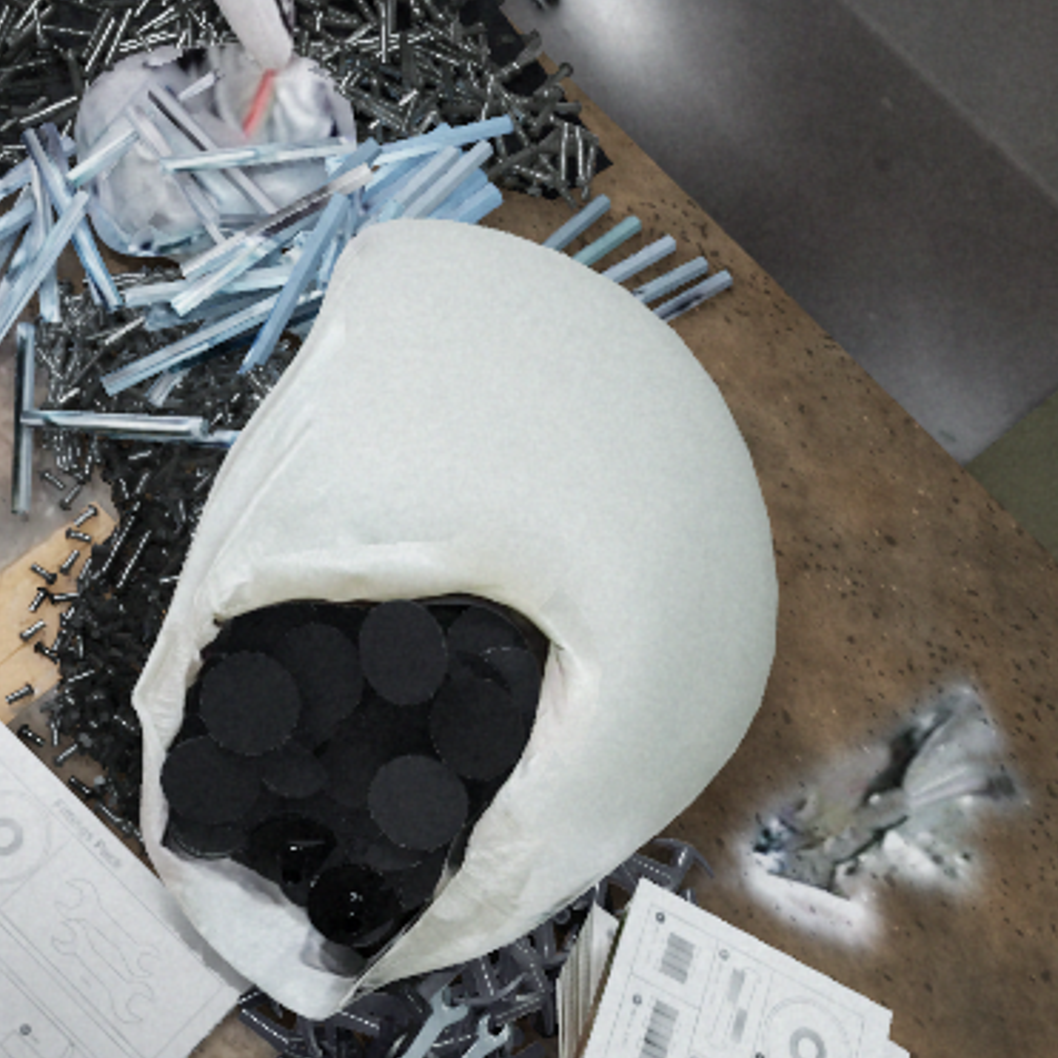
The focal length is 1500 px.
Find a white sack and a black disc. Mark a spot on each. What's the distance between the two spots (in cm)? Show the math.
White sack: pixel (469, 480), depth ~ 106.8 cm
Black disc: pixel (292, 865), depth ~ 116.9 cm
Offset in the image plane ~ 32.5 cm
Depth offset = 116.9 - 106.8 = 10.1 cm
Straight-line distance = sqrt(offset in the image plane**2 + depth offset**2) = sqrt(32.5**2 + 10.1**2) = 34.0 cm
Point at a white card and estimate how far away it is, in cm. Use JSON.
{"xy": [106, 976], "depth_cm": 121.6}
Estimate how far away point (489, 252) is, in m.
1.215
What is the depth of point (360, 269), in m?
1.179
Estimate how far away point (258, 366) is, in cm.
132.9
